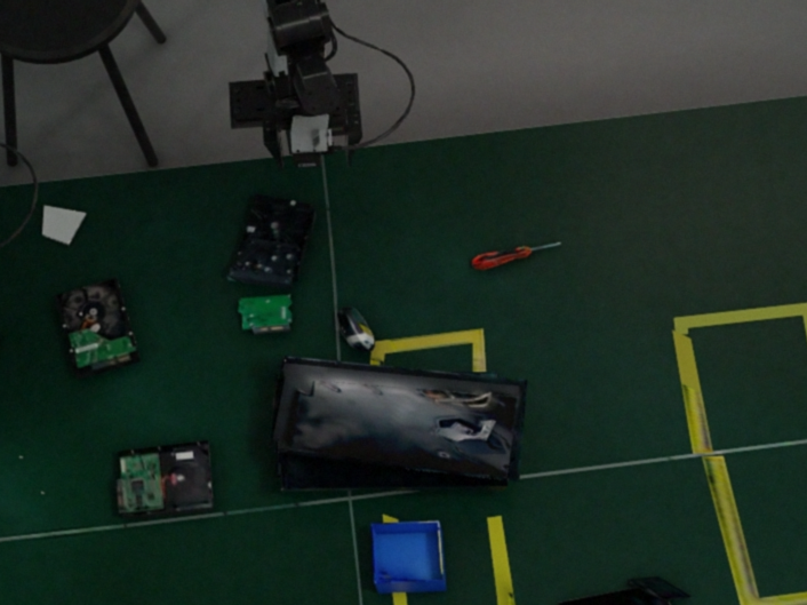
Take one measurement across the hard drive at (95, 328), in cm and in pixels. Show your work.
Actual size ≈ 10.1 cm
Edge pixels: (66, 337), (128, 319)
Size in pixels = √((128 − 66)² + (337 − 319)²) = 65 px
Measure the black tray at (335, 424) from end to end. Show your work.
Actual size ≈ 38.5 cm
Edge pixels: (273, 404), (523, 430)
Size in pixels = √((523 − 273)² + (430 − 404)²) = 251 px
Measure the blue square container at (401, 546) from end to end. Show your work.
Actual size ≈ 10.9 cm
Edge pixels: (372, 558), (443, 555)
Size in pixels = √((443 − 372)² + (558 − 555)²) = 71 px
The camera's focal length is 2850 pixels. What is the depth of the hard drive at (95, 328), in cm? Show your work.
Distance = focal length × actual size / size in pixels = 2850 × 10.1 / 65 = 442.8 cm
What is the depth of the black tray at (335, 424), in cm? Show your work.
Distance = focal length × actual size / size in pixels = 2850 × 38.5 / 251 = 437.2 cm
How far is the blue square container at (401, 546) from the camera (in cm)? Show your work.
Distance = focal length × actual size / size in pixels = 2850 × 10.9 / 71 = 437.5 cm
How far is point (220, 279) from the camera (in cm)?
452.5
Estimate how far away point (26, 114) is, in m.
5.489
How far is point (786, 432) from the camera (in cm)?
442.0
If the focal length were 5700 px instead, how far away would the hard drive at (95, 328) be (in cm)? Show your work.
Distance = focal length × actual size / size in pixels = 5700 × 10.1 / 65 = 885.7 cm
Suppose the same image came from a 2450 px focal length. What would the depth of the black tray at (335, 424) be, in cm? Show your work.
Distance = focal length × actual size / size in pixels = 2450 × 38.5 / 251 = 375.8 cm
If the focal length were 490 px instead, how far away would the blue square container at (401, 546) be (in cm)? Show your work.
Distance = focal length × actual size / size in pixels = 490 × 10.9 / 71 = 75.2 cm
